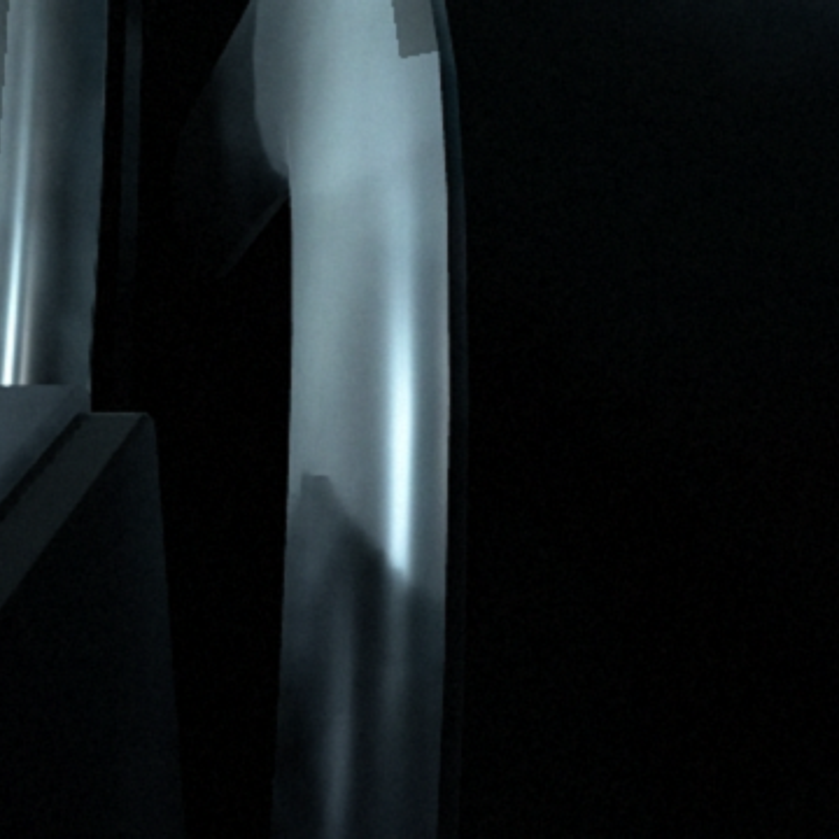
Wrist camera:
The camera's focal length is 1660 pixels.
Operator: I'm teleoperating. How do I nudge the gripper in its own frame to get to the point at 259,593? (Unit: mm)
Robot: Left: 20 millimeters, down: 13 millimeters, forward: 35 millimeters
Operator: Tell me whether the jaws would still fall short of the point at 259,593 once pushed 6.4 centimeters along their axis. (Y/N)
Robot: N
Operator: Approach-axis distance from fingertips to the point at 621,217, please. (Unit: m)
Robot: 0.072 meters
